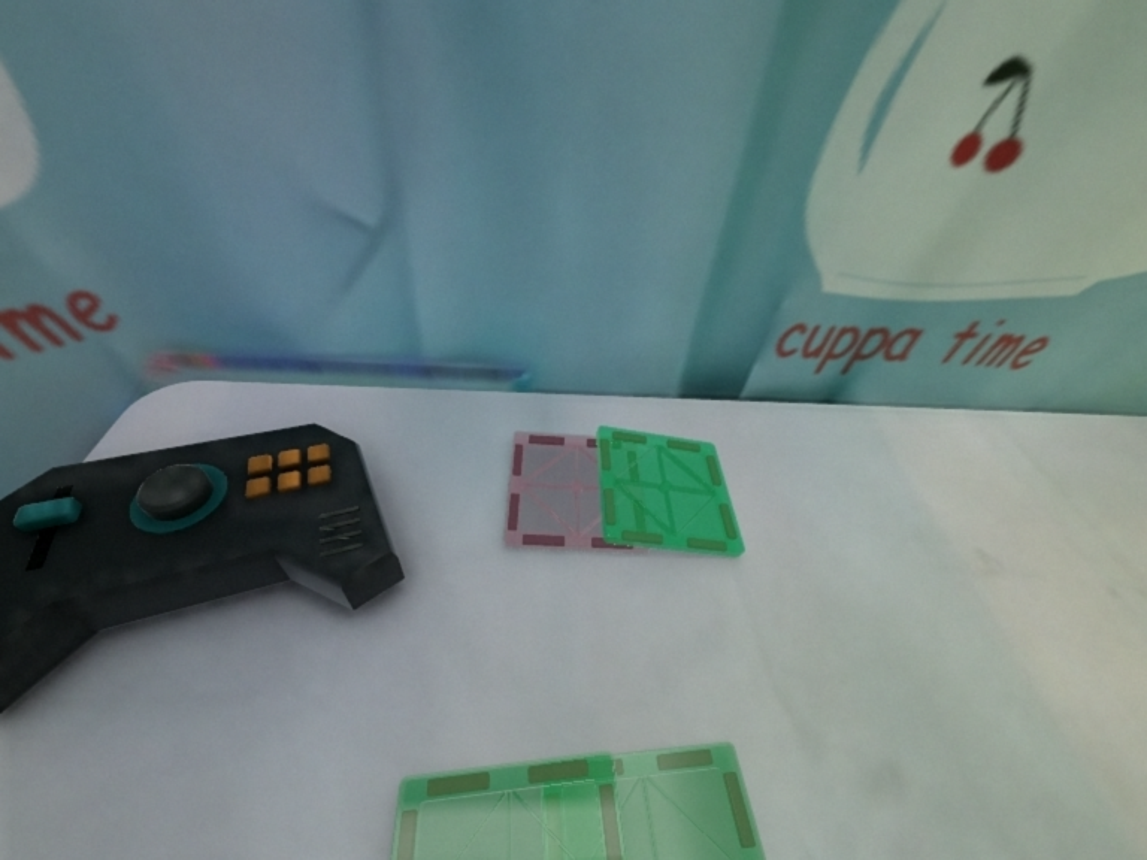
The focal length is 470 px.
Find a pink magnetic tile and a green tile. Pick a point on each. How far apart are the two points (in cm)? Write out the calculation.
Pink magnetic tile: at (557, 471), depth ≈ 26.0 cm
Green tile: at (686, 514), depth ≈ 24.6 cm
Offset across the image ≈ 7.1 cm
Depth offset = 26.0 - 24.6 = 1.4 cm
Distance = √(offset across the image² + depth offset²) = √(7.1² + 1.4²) = 7.2 cm
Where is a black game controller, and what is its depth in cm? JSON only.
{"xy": [60, 575], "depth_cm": 17.0}
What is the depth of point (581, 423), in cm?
29.7
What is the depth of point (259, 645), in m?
0.19
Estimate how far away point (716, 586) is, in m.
0.23
